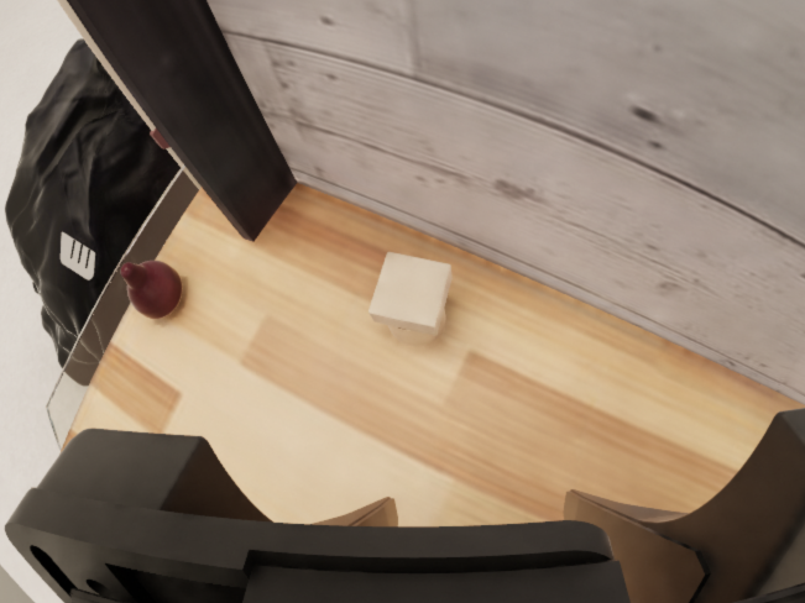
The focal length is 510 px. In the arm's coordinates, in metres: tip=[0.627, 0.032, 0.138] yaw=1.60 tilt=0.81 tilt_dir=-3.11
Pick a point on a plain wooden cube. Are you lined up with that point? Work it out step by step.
Plain wooden cube: pixel (417, 300)
Spot straight below the gripper: (477, 494)
Offset right in the picture ~ -0.022 m
Offset up in the picture ~ 0.081 m
Picture right, in the arm's axes = (cos(yaw), sin(yaw)) = (cos(1.60), sin(1.60)) = (-0.029, 1.000)
Picture up, in the arm's axes = (-sin(yaw), cos(yaw)) = (-1.000, -0.029)
Move = offset right * picture right + offset up * picture up = -0.022 * (-0.029, 1.000) + 0.081 * (-1.000, -0.029) = (-0.080, -0.024) m
Goal = tip + move = (0.627, 0.032) + (-0.080, -0.024) = (0.547, 0.008) m
Length of the move = sqrt((-0.080)**2 + (-0.024)**2) = 0.084 m
Lined up (within 0.02 m)? 0.084 >= 0.02, so no
